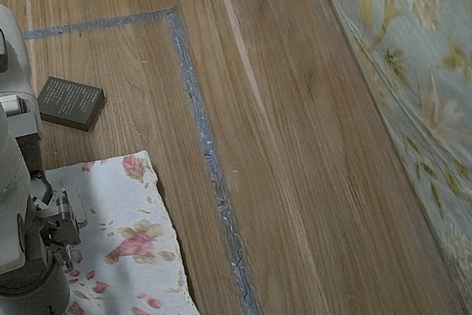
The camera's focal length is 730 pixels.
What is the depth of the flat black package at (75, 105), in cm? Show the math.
Physical span: about 9.6 cm
Edges: (38, 96), (97, 111)
Span in pixels = sqrt((97 - 38)^2 + (111 - 96)^2) = 61 px
Depth = focal length * physical span / span in pixels = 730 * 9.6 / 61 = 114.9 cm
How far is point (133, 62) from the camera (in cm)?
120.0
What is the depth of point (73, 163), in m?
1.086
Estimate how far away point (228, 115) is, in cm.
113.0
